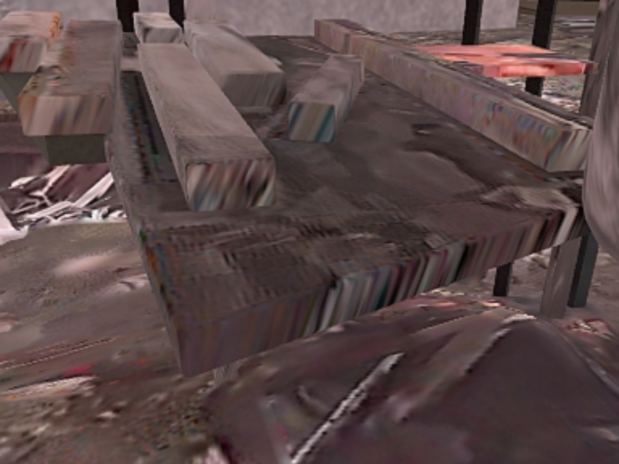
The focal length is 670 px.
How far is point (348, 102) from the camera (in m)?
0.516
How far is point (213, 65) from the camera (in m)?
0.545
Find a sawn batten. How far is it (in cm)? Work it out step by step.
Pixel: (195, 108)
Endpoints: (164, 138), (238, 112)
Size in pixels = √((238 - 164)² + (138 - 112)²) = 78 px
Physical size ≈ 4.7 cm
Distance = focal length · physical size / size in pixels = 670 · 4.7 / 78 = 40.4 cm
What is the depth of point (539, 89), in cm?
123.4
